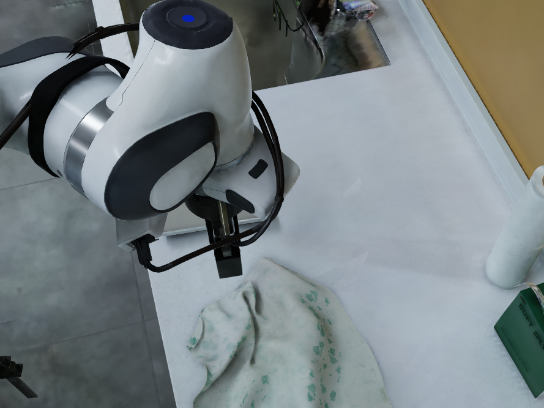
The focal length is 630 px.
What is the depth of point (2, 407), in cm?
169.8
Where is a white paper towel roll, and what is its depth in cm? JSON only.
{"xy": [539, 224], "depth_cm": 81.4}
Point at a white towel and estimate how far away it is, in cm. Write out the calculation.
Pixel: (278, 402)
Endpoints: (192, 405), (354, 325)
Apparent span = √((354 − 192)² + (405 − 325)²) = 181 px
Actual span ≈ 25.5 cm
Distance = focal length × actual span / apparent span = 630 × 25.5 / 181 = 88.8 cm
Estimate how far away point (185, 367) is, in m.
0.882
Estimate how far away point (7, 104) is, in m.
0.479
